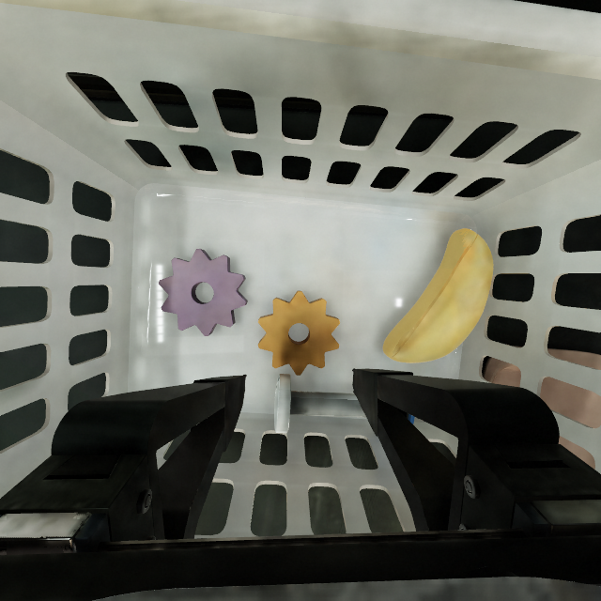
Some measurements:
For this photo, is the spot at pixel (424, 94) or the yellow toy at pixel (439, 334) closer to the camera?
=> The spot at pixel (424, 94).
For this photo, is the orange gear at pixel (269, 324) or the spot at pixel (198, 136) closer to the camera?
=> The spot at pixel (198, 136).
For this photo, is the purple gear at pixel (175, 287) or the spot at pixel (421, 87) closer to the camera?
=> The spot at pixel (421, 87).
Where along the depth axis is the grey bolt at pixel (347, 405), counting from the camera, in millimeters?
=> 175mm.
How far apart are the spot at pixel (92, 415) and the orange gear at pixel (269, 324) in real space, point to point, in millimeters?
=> 122mm.
